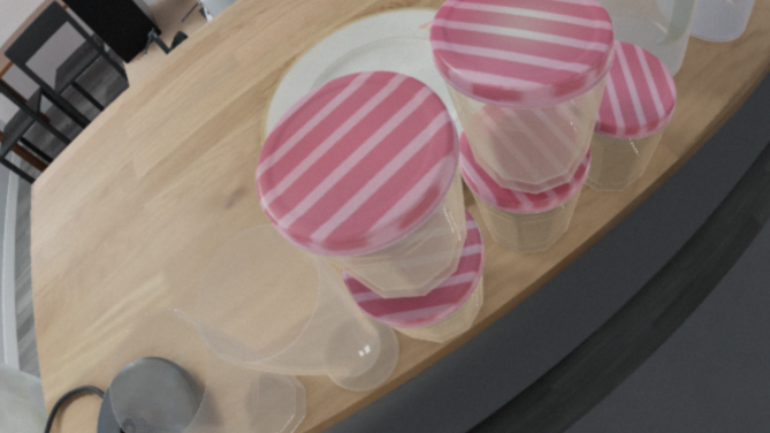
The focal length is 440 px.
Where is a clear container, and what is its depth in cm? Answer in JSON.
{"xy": [242, 289], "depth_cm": 24.5}
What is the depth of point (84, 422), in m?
0.394
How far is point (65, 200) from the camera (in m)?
0.590
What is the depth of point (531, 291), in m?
0.322
